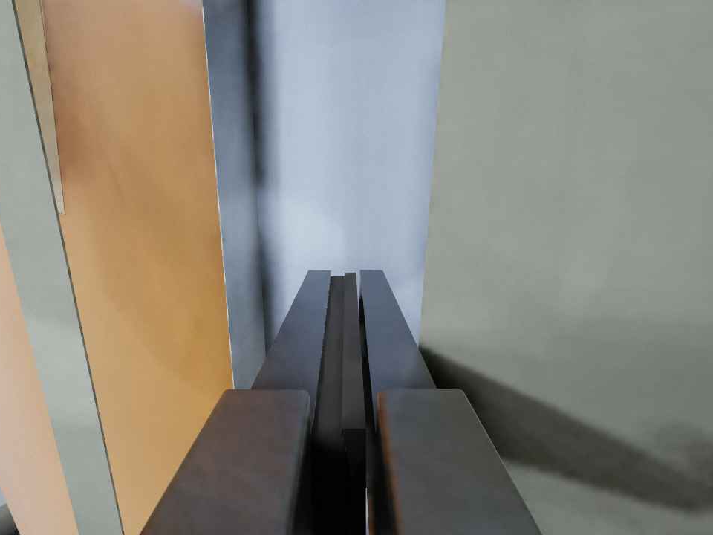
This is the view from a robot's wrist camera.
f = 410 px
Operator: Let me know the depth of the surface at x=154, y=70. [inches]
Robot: 5.3 inches.
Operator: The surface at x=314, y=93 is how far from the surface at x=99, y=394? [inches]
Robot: 10.1 inches.
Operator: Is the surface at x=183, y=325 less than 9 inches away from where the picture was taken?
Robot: Yes.
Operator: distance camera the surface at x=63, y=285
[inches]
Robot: 2.5 inches.
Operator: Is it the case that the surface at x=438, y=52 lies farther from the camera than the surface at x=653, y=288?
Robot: Yes.
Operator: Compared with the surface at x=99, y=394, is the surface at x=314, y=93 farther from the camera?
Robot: No.
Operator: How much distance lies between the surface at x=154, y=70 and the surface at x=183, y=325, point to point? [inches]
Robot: 3.7 inches.
